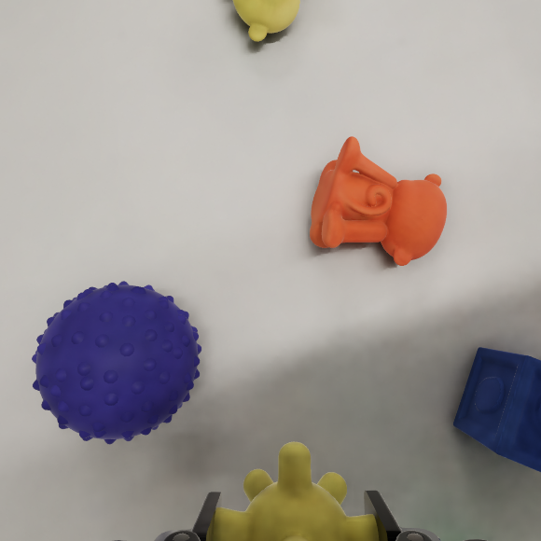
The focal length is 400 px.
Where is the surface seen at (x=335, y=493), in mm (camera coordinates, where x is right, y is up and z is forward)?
(30, -102, 184)

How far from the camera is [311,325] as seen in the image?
0.876 feet

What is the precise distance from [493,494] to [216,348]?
20.0 cm

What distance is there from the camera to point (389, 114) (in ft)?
0.926

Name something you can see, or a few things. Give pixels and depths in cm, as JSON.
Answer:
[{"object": "blue block", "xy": [495, 397], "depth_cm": 22.4}, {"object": "orange toy", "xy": [372, 190], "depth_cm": 23.6}, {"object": "yellow microbe shaped toy", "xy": [298, 527], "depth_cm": 15.1}, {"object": "purple round toy", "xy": [117, 383], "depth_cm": 18.6}]

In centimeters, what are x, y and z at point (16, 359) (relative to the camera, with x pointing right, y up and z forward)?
(-16.7, -5.9, 26.9)

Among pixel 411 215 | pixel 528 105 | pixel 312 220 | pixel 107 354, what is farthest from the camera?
pixel 528 105

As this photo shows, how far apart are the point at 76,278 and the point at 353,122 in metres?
0.219

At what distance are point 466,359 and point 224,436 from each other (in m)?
0.166

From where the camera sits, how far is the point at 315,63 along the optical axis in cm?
28.8

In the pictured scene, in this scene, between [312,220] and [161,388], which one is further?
[312,220]

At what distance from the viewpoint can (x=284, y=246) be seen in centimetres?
27.3

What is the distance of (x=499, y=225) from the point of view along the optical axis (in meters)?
0.272

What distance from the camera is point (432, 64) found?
11.25 inches

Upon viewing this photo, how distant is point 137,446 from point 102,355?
4.18 inches

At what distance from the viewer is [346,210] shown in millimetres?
238

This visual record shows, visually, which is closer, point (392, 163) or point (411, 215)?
point (411, 215)

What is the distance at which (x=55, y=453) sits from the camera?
0.859ft
